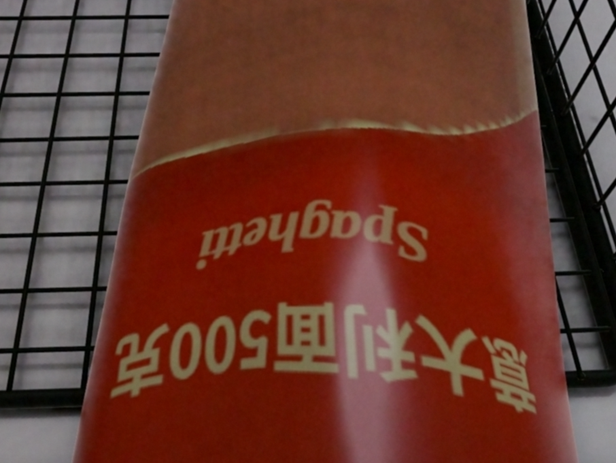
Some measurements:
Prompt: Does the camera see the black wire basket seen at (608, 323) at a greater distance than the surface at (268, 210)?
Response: yes

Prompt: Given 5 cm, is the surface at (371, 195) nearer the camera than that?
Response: no

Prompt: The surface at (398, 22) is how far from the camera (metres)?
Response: about 0.120 m

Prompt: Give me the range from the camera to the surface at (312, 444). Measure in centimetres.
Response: about 7.8 cm

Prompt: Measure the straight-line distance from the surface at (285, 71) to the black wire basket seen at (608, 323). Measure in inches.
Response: about 3.1 in

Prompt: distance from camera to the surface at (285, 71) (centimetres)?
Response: about 11.2 cm

